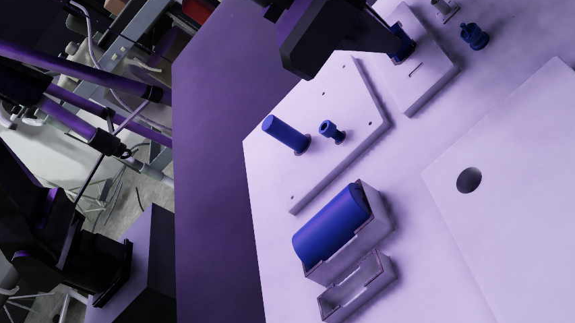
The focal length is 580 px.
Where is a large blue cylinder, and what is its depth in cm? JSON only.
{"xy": [324, 223], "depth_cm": 37.9}
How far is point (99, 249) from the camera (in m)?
0.67
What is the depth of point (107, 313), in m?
0.68
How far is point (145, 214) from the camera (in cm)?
74.2
